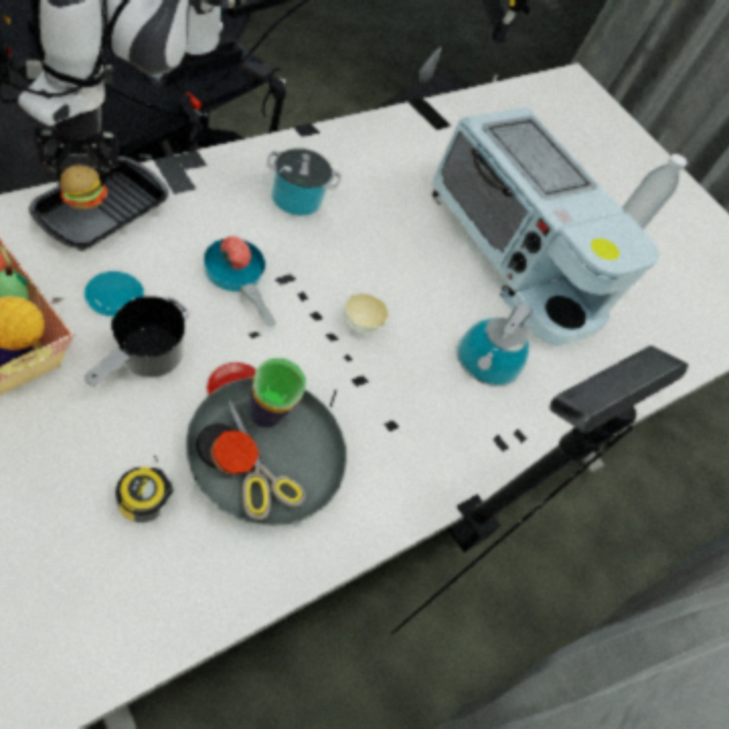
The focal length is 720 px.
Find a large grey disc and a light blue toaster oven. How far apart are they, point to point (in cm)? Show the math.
Large grey disc: pixel (318, 472), depth ≈ 111.3 cm
Light blue toaster oven: pixel (495, 179), depth ≈ 132.2 cm
Gap in the image plane ≈ 61.3 cm
Depth gap = 132.2 - 111.3 = 20.9 cm
Distance = √(gap in the image plane² + depth gap²) = √(61.3² + 20.9²) = 64.8 cm
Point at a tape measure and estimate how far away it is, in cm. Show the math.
Pixel: (150, 491)
Opposite edges: (115, 494), (174, 494)
Apparent size = 174 - 115 = 59 px
Actual size ≈ 8.2 cm
Distance = focal length · actual size / apparent size = 720 · 8.2 / 59 = 100.1 cm
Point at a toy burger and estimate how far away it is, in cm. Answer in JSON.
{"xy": [84, 183], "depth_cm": 123.1}
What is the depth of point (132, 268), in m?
1.292
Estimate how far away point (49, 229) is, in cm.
127.5
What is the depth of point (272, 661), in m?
1.659
